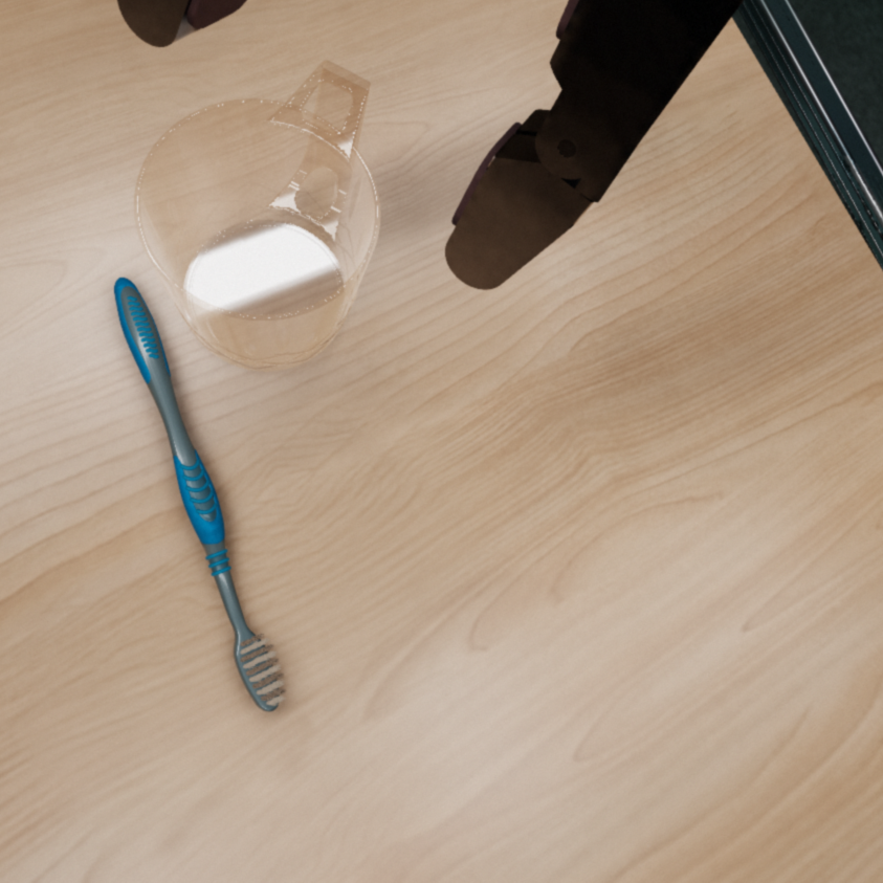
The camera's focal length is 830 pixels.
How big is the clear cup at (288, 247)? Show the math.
Actual size ≈ 10.0 cm
Edge pixels: (231, 100), (327, 346)
Size in pixels = √((327 − 231)² + (346 − 100)²) = 264 px
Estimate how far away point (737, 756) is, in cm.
36.9
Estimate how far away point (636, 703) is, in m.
0.363
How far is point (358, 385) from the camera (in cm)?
36.4
